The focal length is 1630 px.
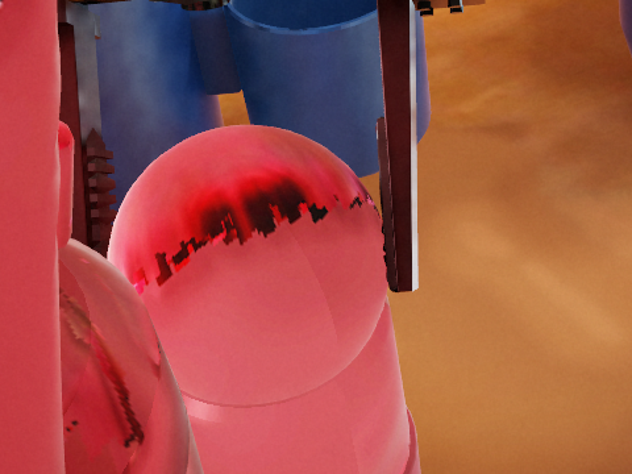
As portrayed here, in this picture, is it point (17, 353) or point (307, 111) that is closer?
point (17, 353)

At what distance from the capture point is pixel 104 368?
0.330 meters

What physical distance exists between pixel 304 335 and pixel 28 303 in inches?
6.16

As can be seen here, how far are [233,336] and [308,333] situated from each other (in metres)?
0.019

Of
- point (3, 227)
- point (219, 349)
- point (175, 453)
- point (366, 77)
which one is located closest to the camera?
point (3, 227)

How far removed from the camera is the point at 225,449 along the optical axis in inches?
16.78

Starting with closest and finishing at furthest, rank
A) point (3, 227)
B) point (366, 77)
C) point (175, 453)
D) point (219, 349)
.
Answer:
1. point (3, 227)
2. point (175, 453)
3. point (219, 349)
4. point (366, 77)

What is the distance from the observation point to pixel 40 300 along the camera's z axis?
0.250m

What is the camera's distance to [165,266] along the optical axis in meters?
0.397

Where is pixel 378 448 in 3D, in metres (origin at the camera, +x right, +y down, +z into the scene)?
(0.017, 0.057, 0.443)

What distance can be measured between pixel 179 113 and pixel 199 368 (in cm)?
25.2

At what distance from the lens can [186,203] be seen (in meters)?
0.398

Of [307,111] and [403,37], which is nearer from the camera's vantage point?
[403,37]

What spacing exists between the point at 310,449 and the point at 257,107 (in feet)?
0.805

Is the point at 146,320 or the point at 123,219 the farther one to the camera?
the point at 123,219

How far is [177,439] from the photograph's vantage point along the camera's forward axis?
34.4cm

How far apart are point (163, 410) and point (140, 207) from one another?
0.083 meters

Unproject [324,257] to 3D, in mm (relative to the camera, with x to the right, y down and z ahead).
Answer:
(2, 5, 397)

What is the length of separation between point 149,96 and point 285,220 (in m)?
0.240

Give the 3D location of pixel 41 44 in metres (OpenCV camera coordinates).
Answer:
(-0.044, -0.031, 0.261)

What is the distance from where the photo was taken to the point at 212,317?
15.52 inches

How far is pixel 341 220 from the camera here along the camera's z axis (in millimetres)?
403

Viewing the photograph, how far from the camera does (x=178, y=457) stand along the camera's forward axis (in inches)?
13.53
